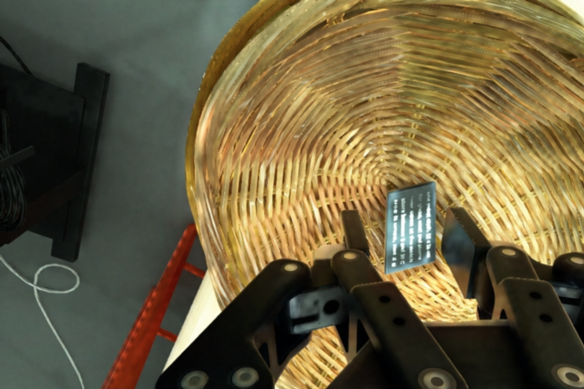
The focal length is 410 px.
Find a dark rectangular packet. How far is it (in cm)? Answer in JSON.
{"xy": [419, 221], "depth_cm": 17.4}
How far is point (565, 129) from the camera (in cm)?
13.3
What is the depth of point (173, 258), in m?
1.148
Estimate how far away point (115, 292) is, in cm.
143.6
